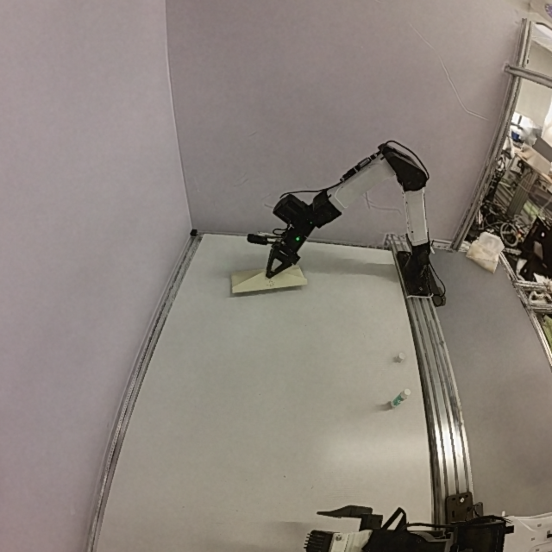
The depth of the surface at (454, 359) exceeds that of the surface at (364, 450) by 0.155 m.
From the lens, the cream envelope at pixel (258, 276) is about 0.807 m away.
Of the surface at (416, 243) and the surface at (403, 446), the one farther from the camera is the surface at (416, 243).
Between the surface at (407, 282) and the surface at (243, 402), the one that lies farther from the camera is the surface at (407, 282).
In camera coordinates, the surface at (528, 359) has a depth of 0.653 m.
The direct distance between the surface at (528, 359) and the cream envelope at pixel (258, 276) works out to 0.934 m.
